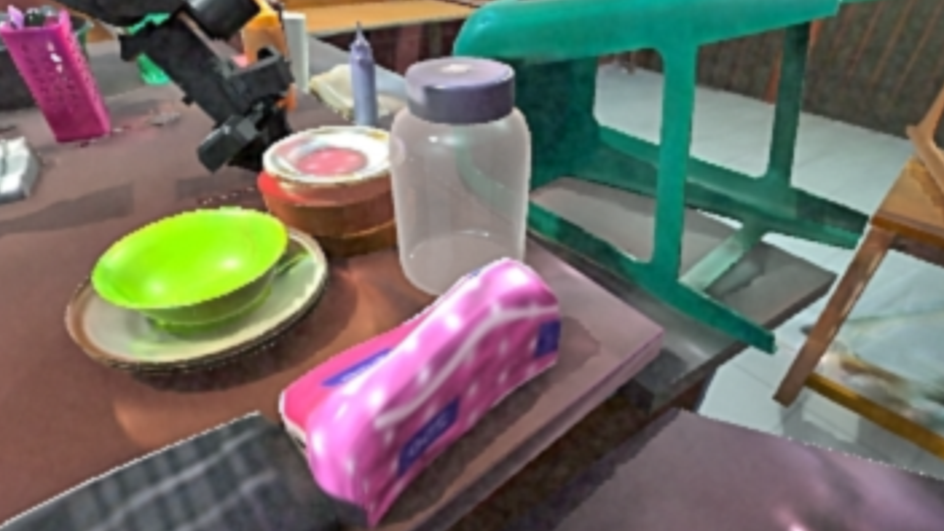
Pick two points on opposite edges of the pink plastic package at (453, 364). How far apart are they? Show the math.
Real size ~ 19.8 cm
Opposite edges: (311, 471), (549, 292)
Size in the image = sqrt((549 - 311)**2 + (471 - 292)**2) = 298 px
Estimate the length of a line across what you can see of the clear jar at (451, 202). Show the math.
Real size ~ 11.9 cm
Opposite edges: (394, 202), (528, 202)
Size in the image = 528 - 394 = 134 px
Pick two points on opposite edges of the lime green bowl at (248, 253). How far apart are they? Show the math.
Real size ~ 14.5 cm
Opposite edges: (96, 266), (276, 266)
Size in the image = 276 - 96 = 180 px
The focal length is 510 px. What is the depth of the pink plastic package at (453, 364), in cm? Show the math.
Depth = focal length * real size / size in the image = 510 * 19.8 / 298 = 33.9 cm
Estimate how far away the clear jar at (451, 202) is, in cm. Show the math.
Depth = focal length * real size / size in the image = 510 * 11.9 / 134 = 45.3 cm
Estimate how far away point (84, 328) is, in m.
0.401
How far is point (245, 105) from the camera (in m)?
0.581
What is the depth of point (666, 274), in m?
0.546
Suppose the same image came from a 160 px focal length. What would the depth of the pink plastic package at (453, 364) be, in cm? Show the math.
Depth = focal length * real size / size in the image = 160 * 19.8 / 298 = 10.6 cm
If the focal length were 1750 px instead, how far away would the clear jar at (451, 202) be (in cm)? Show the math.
Depth = focal length * real size / size in the image = 1750 * 11.9 / 134 = 155.4 cm
